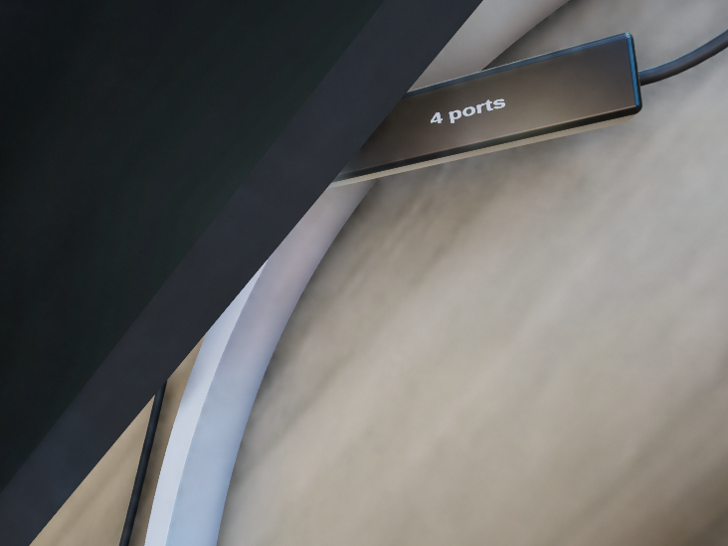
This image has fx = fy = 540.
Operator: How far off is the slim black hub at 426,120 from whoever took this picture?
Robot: Around 5.5 inches.
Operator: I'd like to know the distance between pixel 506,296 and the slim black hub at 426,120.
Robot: Best guess: 2.2 inches.
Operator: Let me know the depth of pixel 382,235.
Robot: It's about 7.2 inches away.
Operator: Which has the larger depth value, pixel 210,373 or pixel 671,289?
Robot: Pixel 210,373.
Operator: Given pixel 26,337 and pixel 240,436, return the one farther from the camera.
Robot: Pixel 240,436 is further.
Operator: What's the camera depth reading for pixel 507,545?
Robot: Roughly 5.5 inches.
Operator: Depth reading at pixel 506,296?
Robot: It's about 6.1 inches away.
